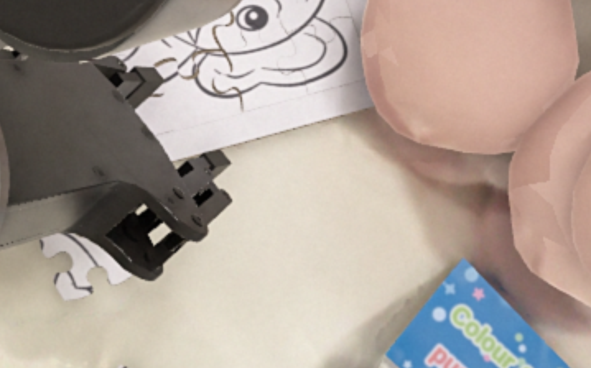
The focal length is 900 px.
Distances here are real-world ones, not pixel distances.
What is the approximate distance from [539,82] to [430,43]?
0.150 feet

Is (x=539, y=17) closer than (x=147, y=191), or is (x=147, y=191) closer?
(x=147, y=191)

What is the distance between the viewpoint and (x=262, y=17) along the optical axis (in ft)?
1.254

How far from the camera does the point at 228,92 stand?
0.374 meters

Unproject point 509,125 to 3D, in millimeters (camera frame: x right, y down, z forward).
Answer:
(83, -23, 350)

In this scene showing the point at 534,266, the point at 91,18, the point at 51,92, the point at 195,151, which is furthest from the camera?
the point at 195,151

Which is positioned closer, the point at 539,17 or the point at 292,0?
the point at 539,17

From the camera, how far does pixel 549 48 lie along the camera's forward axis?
35.0cm

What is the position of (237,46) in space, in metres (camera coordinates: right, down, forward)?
(-0.024, -0.057, 0.379)

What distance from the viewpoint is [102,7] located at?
4.10 inches

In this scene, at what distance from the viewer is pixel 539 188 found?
33.8 centimetres

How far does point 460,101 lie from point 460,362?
10.4 cm

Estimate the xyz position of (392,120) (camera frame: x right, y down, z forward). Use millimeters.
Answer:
(38, -25, 356)

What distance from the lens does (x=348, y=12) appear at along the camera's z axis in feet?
1.271

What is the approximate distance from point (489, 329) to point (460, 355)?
0.055 ft

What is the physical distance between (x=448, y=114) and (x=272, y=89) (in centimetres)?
7.6

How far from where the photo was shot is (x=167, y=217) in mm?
259

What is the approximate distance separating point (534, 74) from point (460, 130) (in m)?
0.036

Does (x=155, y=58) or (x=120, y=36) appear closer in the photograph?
(x=120, y=36)

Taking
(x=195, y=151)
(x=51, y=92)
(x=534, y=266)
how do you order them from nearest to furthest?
(x=51, y=92), (x=534, y=266), (x=195, y=151)

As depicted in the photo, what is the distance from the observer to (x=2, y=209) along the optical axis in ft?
0.615

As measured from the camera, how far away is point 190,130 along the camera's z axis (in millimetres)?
370

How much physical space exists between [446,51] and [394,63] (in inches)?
0.82
